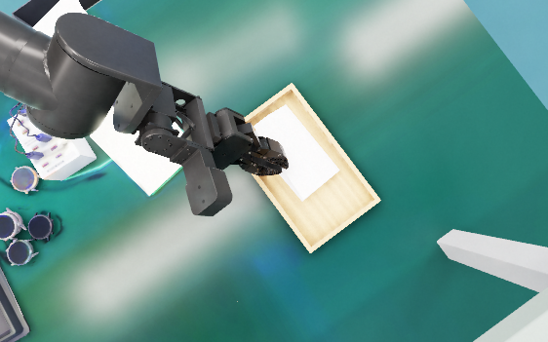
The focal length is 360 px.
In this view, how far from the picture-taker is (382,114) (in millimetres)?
689

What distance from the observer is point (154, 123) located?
42.7cm

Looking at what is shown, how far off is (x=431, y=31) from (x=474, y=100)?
0.513 ft

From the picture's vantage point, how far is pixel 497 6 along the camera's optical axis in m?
1.473

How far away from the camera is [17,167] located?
0.700 m

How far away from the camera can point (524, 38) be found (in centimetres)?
146.1

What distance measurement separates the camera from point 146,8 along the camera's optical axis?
0.716 metres

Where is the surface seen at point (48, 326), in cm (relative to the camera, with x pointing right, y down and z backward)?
(-41.8, 29.0, -67.7)

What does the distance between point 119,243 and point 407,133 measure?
0.581 metres

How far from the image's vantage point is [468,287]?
0.663m

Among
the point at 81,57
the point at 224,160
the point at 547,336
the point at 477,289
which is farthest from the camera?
the point at 477,289

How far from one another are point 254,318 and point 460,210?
0.434 metres

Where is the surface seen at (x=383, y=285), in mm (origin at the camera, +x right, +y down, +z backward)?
(203, 213, -667)

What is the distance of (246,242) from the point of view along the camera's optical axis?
67.9 centimetres

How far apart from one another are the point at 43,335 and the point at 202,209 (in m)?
0.491

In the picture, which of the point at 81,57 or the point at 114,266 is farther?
the point at 114,266

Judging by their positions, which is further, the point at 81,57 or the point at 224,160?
the point at 224,160
